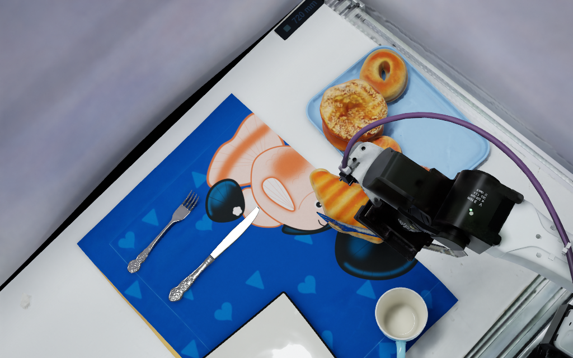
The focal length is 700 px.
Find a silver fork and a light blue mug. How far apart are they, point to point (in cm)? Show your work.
Silver fork: at (178, 215), depth ≈ 133.1 cm
Light blue mug: at (403, 318), depth ≈ 120.7 cm
Offset in the image plane ≈ 44.2 cm
Depth offset = 133.1 - 120.7 = 12.4 cm
Total distance = sqrt(offset in the image plane^2 + depth offset^2) = sqrt(44.2^2 + 12.4^2) = 45.9 cm
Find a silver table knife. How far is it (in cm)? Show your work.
Position in the image: (176, 295)
Opposite edges: (169, 300), (258, 212)
Apparent size = sqrt((258 - 169)^2 + (300 - 212)^2) = 125 px
True size ≈ 23.1 cm
Distance from the camera = focal length * true size / apparent size = 700 * 23.1 / 125 = 129.4 cm
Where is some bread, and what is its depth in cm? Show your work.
Position in the image: (372, 70)
Opposite edges: (368, 56), (405, 89)
Apparent size = sqrt((405 - 368)^2 + (89 - 56)^2) = 50 px
True size ≈ 9.9 cm
Distance from the camera = focal length * true size / apparent size = 700 * 9.9 / 50 = 138.6 cm
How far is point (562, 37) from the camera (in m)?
1.054
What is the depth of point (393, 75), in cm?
132.6
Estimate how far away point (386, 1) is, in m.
1.387
